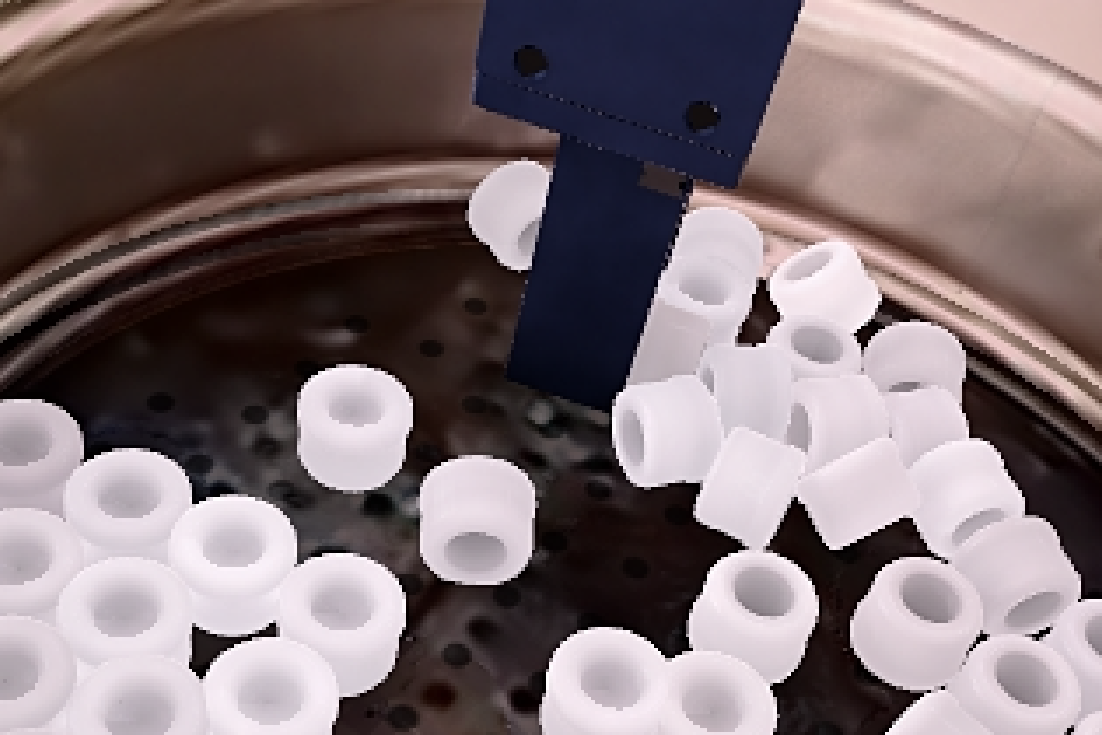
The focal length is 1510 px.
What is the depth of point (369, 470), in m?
0.315
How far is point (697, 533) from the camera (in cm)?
32.7
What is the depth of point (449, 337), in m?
0.357
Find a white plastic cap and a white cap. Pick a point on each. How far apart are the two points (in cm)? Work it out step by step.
White plastic cap: pixel (337, 425), depth ≈ 30.9 cm
White cap: pixel (1, 579), depth ≈ 27.6 cm
Gap in the image plane ≈ 6.4 cm
Depth gap = 30.9 − 27.6 = 3.3 cm
Total distance = √(gap in the image plane² + depth gap²) = √(6.4² + 3.3²) = 7.2 cm
